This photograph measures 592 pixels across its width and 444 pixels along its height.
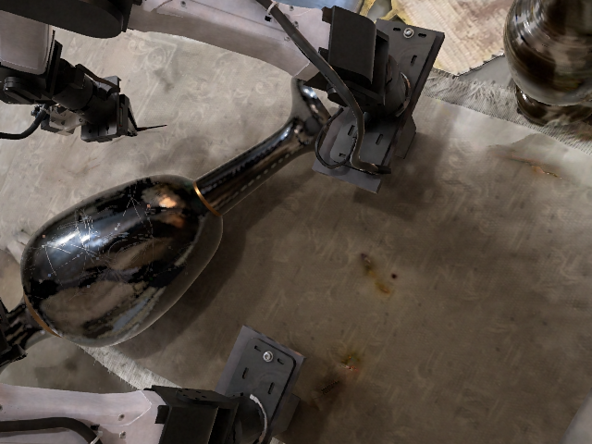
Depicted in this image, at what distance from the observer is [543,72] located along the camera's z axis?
57.3 cm

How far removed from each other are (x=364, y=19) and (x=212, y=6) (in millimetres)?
167

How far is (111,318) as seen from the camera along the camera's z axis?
732mm

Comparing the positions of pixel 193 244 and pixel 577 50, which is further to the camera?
pixel 193 244

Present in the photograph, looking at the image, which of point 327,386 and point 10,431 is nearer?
point 10,431

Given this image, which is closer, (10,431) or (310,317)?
(10,431)

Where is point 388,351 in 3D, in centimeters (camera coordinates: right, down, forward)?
(13.6, 19.0, 74.9)

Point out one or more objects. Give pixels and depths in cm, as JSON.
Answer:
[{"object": "dark black vase", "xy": [109, 289], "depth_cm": 71.3}]

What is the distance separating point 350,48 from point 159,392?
1.363ft

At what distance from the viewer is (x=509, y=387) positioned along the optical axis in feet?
2.246

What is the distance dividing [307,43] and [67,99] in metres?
0.404

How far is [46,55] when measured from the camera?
0.606 metres

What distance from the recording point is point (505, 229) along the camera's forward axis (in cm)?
72.5

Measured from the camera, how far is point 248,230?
0.869 m

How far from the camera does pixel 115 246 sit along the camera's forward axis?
0.709 m

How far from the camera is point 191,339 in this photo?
868mm

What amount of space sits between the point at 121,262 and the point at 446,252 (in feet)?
1.529

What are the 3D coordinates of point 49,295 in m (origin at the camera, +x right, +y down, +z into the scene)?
(-0.344, 0.103, 0.710)
